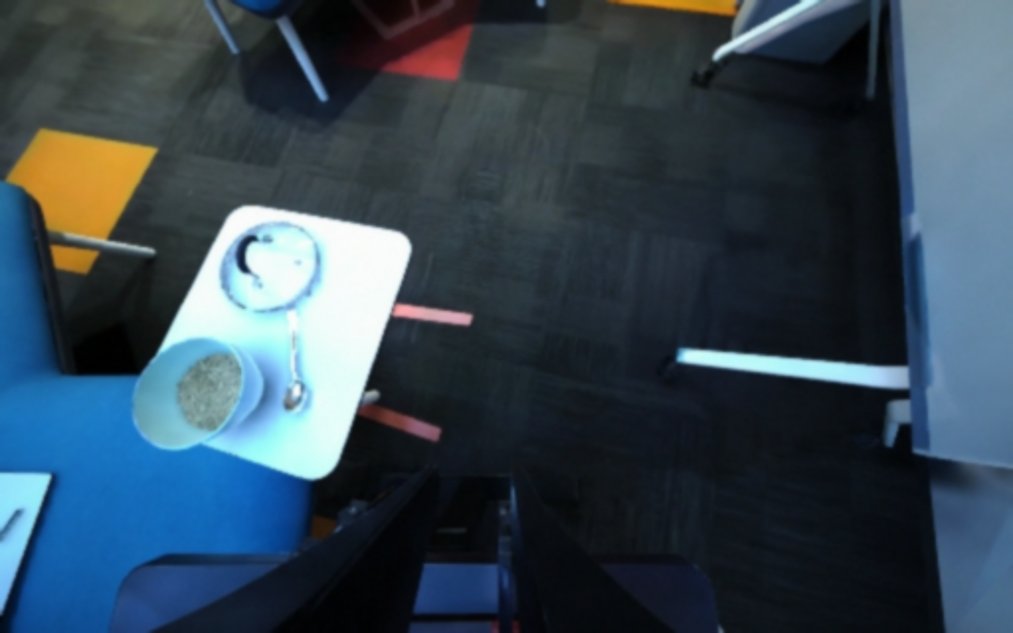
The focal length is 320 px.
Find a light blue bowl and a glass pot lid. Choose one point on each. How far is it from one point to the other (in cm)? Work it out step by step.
Light blue bowl: at (169, 432), depth ≈ 44.4 cm
Glass pot lid: at (283, 260), depth ≈ 53.5 cm
Difference across the image ≈ 27.4 cm
Depth difference = 53.5 - 44.4 = 9.1 cm
Total distance = √(difference across the image² + depth difference²) = √(27.4² + 9.1²) = 28.9 cm
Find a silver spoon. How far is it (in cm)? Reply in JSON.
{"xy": [293, 398], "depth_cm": 49.7}
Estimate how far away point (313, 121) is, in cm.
141.9
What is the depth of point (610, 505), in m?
1.005
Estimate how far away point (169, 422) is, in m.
0.453
